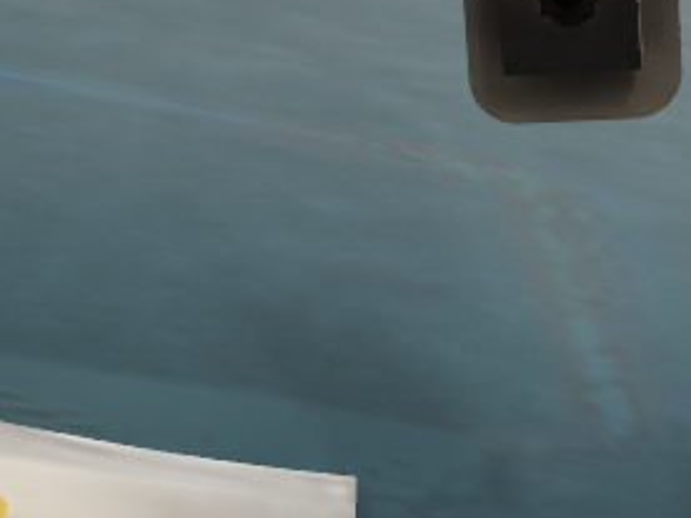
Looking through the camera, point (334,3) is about 623 mm away.
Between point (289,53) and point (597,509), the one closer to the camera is point (597,509).
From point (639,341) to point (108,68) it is 138 mm.
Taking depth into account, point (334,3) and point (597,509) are 273 mm apart.
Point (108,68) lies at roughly 529 mm from the camera.
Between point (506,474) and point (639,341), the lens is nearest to point (506,474).
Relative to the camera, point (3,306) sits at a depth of 394 mm.
